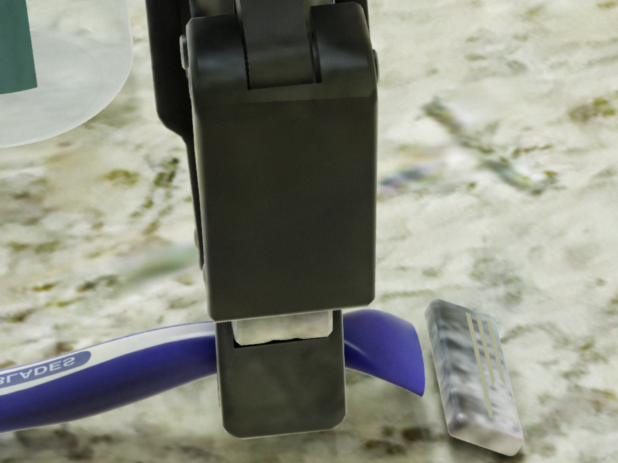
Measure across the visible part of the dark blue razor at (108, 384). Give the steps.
True size ≈ 1.3 cm
Endpoints: (97, 343), (115, 409)
Size in the image = √((115 - 97)² + (409 - 343)²) = 68 px
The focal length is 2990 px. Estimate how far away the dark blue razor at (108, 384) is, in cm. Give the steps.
Distance from the camera = focal length × true size / size in the image = 2990 × 1.3 / 68 = 57.2 cm
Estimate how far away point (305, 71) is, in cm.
43.3
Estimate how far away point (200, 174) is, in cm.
44.4
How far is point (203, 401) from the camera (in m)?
0.56
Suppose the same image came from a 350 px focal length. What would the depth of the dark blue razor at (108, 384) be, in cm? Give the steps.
Distance from the camera = focal length × true size / size in the image = 350 × 1.3 / 68 = 6.7 cm
